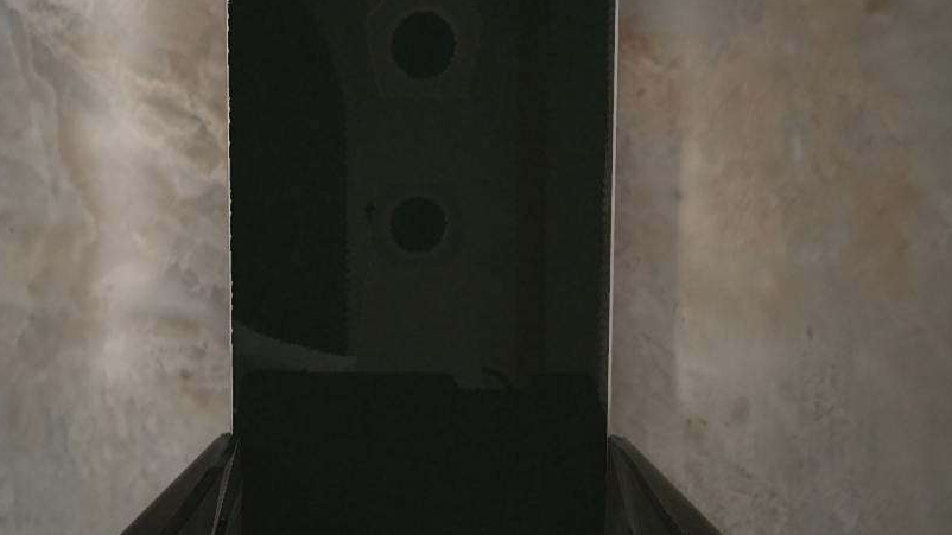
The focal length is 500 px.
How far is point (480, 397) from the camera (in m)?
0.094
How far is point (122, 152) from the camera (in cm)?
13.8
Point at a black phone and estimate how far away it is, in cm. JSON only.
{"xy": [380, 180], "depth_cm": 9.3}
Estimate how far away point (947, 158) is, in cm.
12.9
